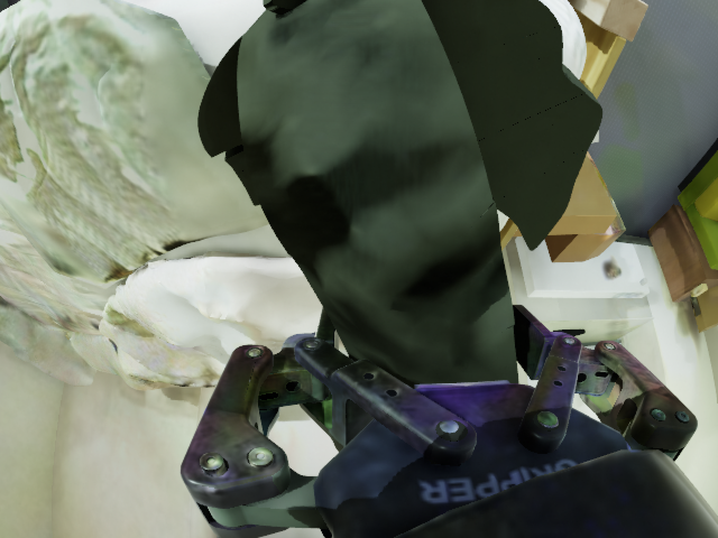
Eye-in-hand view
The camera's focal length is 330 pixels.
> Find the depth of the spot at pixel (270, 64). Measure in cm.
around 8 centimeters
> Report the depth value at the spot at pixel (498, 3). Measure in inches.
around 4 inches
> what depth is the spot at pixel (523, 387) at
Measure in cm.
around 9 centimeters
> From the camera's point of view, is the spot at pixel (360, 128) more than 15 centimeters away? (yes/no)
no
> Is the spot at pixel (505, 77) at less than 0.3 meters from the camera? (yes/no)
yes
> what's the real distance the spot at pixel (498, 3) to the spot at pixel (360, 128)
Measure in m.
around 0.09 meters
